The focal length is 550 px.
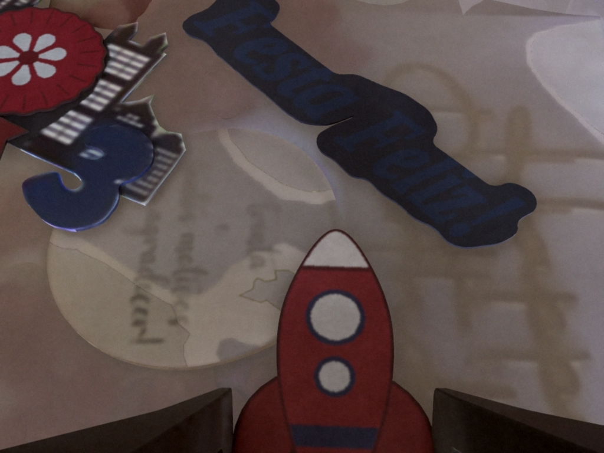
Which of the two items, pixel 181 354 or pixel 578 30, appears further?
pixel 578 30

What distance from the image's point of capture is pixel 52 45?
205mm

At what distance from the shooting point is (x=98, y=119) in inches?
7.42

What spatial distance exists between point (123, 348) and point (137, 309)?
0.037 ft

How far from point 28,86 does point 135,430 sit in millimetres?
163

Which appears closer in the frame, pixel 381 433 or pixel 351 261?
pixel 381 433

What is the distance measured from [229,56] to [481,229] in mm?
109

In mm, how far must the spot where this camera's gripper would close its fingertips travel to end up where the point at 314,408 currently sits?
5

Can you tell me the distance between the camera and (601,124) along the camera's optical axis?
0.187m

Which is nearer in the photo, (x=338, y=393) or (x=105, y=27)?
(x=338, y=393)

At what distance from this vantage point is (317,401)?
0.126 metres

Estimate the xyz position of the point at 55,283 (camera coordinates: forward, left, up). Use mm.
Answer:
(158, 70, -16)

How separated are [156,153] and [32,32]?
0.252 ft

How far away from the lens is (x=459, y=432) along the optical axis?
10.1cm

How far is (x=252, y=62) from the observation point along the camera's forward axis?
0.202 metres

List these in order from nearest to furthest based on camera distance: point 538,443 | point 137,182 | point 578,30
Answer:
point 538,443
point 137,182
point 578,30

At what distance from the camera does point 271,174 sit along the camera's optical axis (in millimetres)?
179

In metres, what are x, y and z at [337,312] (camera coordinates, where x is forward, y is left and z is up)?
(0.138, -0.009, -0.021)

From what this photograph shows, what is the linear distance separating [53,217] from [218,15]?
10.2cm

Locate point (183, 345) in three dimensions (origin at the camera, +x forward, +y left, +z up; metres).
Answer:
(0.148, 0.032, -0.032)

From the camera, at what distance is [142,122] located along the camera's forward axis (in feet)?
0.617

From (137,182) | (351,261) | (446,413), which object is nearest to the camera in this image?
(446,413)

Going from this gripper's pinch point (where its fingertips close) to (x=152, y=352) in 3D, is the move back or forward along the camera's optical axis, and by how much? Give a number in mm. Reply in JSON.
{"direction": "forward", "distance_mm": 25}

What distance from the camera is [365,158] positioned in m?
0.178

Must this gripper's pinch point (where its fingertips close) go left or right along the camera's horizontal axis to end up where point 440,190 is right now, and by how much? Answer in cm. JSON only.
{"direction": "right", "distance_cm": 3.6}

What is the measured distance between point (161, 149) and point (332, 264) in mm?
75

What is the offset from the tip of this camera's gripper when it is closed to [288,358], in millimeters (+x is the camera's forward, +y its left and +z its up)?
(10, 10, 10)
